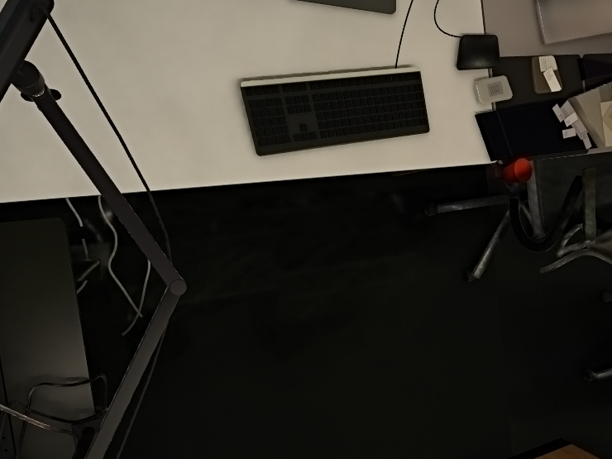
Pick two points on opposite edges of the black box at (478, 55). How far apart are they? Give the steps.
Real size ≈ 8.9 cm
Endpoints: (478, 34), (478, 69)
Size in the image = 69 - 34 = 35 px
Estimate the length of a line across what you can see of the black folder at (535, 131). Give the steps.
Real size ≈ 14.4 cm
Endpoints: (532, 104), (539, 155)
Size in the image = sqrt((539 - 532)^2 + (155 - 104)^2) = 51 px
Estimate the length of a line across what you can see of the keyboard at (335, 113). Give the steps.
Real size ≈ 16.7 cm
Endpoints: (330, 73), (340, 145)
Size in the image = sqrt((340 - 330)^2 + (145 - 73)^2) = 73 px
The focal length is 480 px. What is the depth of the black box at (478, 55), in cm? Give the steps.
Distance = focal length * real size / size in the image = 480 * 8.9 / 35 = 122.1 cm
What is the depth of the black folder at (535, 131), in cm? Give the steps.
Distance = focal length * real size / size in the image = 480 * 14.4 / 51 = 135.5 cm
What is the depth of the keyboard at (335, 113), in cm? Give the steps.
Distance = focal length * real size / size in the image = 480 * 16.7 / 73 = 109.8 cm
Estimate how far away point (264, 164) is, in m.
1.116
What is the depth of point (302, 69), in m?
1.139
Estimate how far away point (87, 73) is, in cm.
98.0
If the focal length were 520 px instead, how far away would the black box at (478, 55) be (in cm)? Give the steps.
Distance = focal length * real size / size in the image = 520 * 8.9 / 35 = 132.2 cm
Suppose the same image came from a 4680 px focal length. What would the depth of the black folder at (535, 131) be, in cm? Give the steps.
Distance = focal length * real size / size in the image = 4680 * 14.4 / 51 = 1321.4 cm
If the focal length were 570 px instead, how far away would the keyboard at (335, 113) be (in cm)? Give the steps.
Distance = focal length * real size / size in the image = 570 * 16.7 / 73 = 130.4 cm
